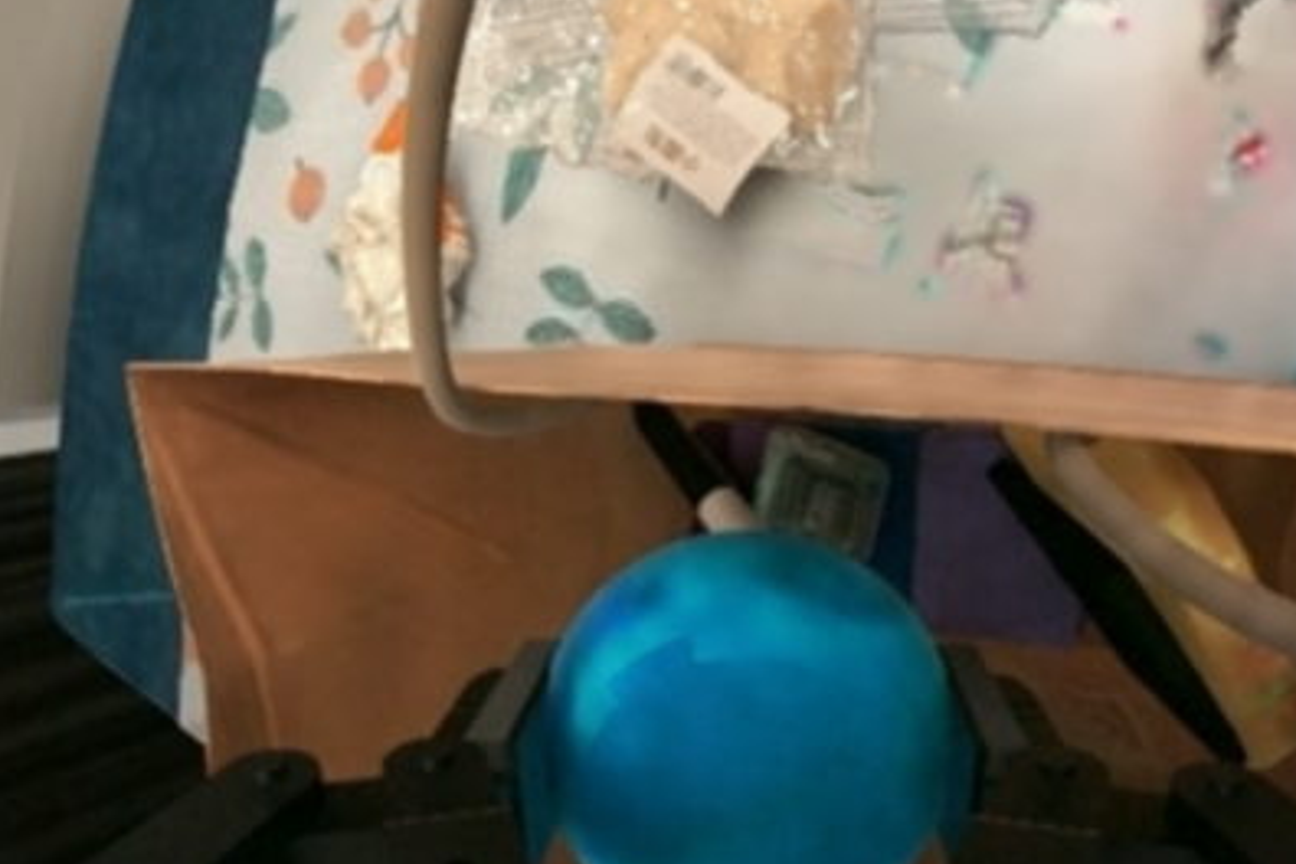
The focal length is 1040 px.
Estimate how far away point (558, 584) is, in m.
0.270
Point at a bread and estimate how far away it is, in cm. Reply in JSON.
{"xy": [652, 21], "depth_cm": 32.2}
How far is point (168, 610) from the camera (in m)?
0.531
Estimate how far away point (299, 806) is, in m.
0.099
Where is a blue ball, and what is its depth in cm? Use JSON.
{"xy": [728, 810], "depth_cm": 11.4}
